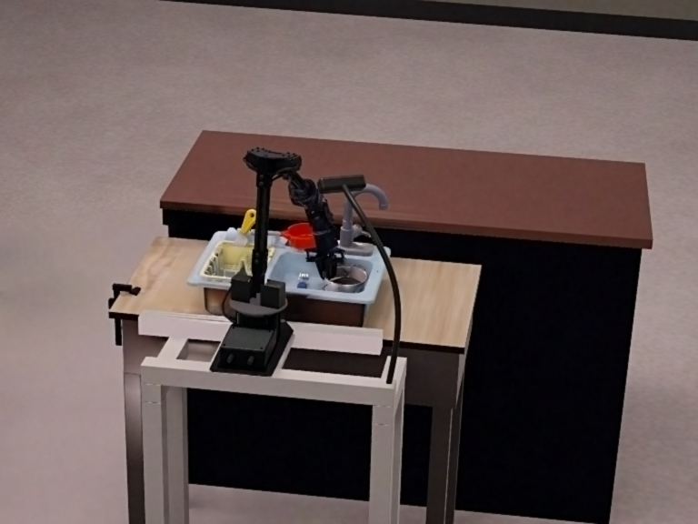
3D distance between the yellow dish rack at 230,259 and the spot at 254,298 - 1.0 feet
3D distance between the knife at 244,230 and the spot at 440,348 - 1.7 feet
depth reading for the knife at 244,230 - 11.3 feet
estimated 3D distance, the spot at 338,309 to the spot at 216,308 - 0.9 feet
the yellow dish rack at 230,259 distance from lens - 11.4 feet
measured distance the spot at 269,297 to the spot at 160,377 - 0.9 feet
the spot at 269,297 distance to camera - 10.3 feet
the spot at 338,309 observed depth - 10.8 feet
